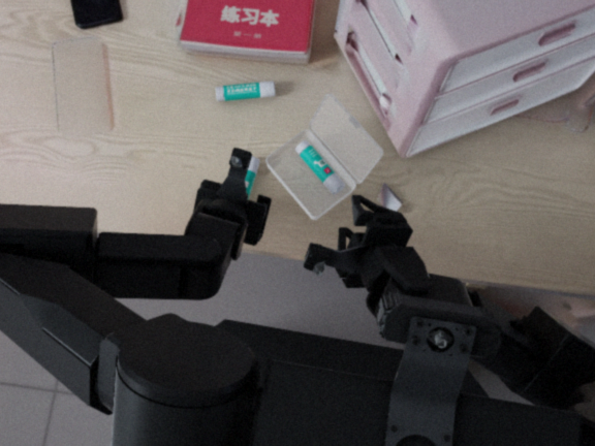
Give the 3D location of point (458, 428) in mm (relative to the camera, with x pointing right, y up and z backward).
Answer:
(129, -166, -569)

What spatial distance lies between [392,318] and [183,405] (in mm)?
179

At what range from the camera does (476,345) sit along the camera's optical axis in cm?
54.9

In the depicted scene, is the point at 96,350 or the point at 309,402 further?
the point at 96,350

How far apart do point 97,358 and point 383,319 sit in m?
0.27

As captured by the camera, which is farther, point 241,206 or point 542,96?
point 542,96

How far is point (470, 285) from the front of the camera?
1.70 m

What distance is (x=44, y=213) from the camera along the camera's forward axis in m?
0.83

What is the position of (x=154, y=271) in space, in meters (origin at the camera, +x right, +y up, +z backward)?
(-0.173, -0.058, -0.835)

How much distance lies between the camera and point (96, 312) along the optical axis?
2.212 ft

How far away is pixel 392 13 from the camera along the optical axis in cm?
94.6

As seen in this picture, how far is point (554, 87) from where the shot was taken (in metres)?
1.14

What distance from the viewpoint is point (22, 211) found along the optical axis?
0.83 m

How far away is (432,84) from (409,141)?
17.4cm

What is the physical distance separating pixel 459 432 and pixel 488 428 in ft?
0.08

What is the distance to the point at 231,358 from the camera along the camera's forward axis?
604 millimetres

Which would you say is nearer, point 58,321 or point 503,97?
point 58,321

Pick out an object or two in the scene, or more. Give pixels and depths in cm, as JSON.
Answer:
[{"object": "green glue stick", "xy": [334, 186], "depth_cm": 109.1}]
